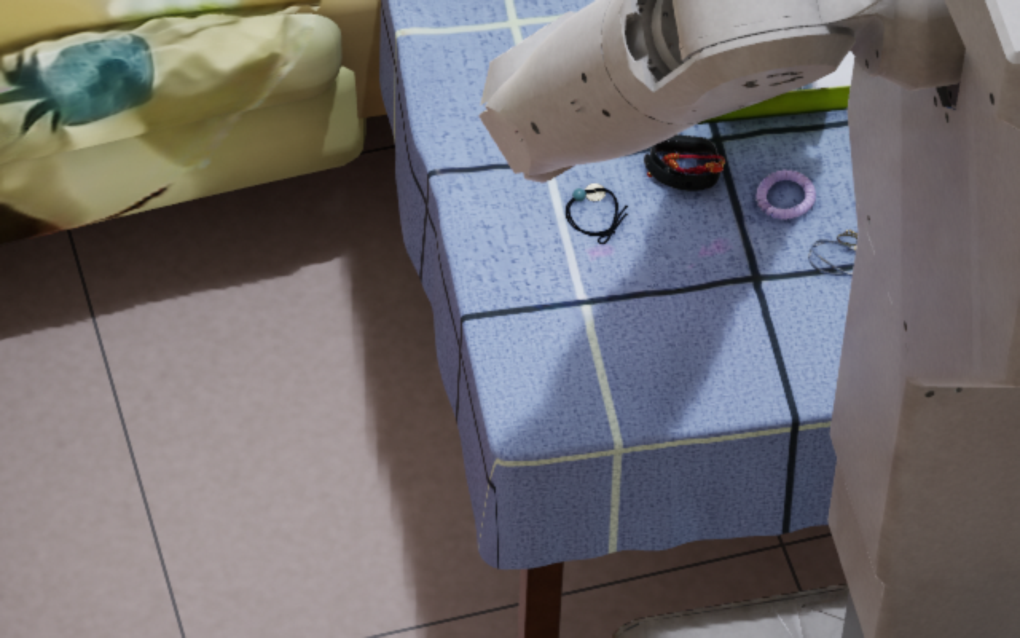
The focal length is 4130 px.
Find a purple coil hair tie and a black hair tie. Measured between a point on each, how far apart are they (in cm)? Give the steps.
Purple coil hair tie: pixel (799, 209), depth ≈ 374.8 cm
Black hair tie: pixel (598, 193), depth ≈ 376.1 cm
Gap across the image ≈ 18.2 cm
Depth gap = 376.1 − 374.8 = 1.3 cm
Distance = √(gap across the image² + depth gap²) = √(18.2² + 1.3²) = 18.2 cm
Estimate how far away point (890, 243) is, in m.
3.095
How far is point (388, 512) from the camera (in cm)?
412.8
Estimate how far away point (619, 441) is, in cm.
359.3
